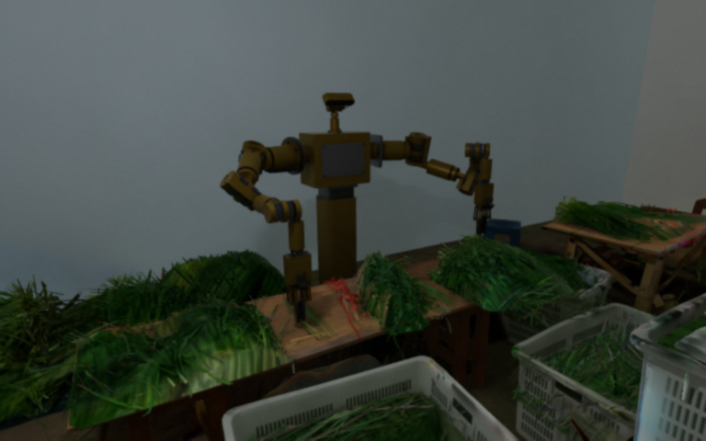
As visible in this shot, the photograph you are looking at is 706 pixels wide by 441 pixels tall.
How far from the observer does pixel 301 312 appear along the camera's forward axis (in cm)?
138.3

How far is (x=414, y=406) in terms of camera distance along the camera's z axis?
50.27 inches

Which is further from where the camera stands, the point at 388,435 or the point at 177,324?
the point at 177,324

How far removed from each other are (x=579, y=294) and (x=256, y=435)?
4.915ft

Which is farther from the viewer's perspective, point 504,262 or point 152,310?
point 152,310

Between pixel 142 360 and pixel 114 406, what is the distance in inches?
5.22

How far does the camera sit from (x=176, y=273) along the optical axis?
2.339 meters

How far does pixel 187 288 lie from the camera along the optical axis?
2.280m

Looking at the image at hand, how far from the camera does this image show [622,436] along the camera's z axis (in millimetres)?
1162

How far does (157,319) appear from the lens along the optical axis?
1944 millimetres

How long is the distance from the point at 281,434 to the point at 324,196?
1149 mm

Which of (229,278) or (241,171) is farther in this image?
(229,278)

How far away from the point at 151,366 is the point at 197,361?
4.68 inches

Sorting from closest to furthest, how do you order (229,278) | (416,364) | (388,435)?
(388,435) < (416,364) < (229,278)

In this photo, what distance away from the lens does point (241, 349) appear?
121.8 centimetres

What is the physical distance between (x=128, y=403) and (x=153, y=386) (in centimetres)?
7.1

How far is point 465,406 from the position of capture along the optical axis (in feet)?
3.936

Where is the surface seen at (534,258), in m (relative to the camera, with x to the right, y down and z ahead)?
(0.750, 0.158, 1.700)

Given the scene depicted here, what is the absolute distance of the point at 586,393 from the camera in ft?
3.987

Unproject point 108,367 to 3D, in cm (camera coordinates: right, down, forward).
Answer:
(-66.3, 39.9, 111.4)

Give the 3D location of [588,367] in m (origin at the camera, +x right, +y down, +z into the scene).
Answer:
(0.834, 0.522, 1.455)

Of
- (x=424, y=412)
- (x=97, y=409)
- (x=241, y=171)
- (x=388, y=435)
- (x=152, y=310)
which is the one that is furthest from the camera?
(x=152, y=310)

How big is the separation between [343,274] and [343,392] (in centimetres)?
88.3
